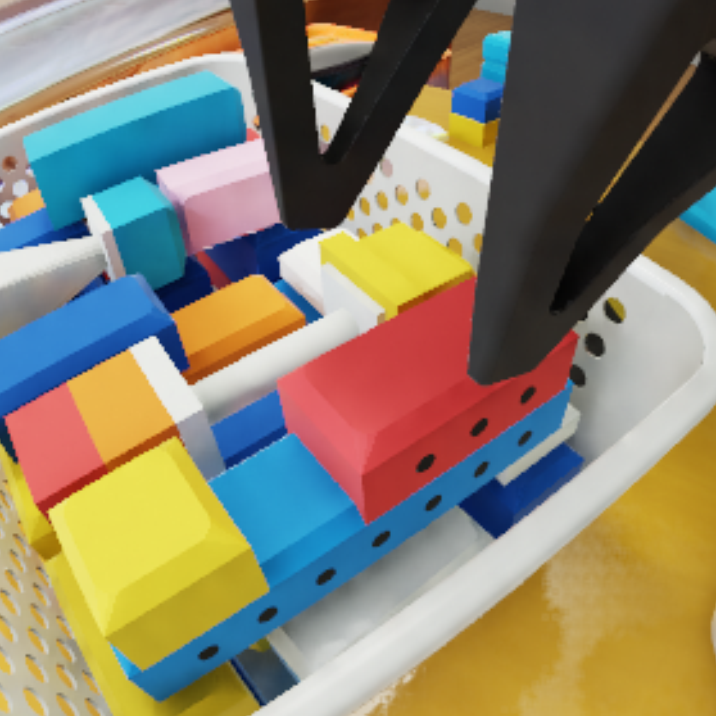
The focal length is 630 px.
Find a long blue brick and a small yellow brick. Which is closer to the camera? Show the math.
Long blue brick: pixel (291, 514), depth ~ 13.2 cm
Small yellow brick: pixel (119, 529), depth ~ 10.5 cm
Depths: 10.5 < 13.2
Closer: small yellow brick
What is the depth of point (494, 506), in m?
0.191
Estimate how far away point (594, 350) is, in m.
0.269
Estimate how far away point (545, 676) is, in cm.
20.0
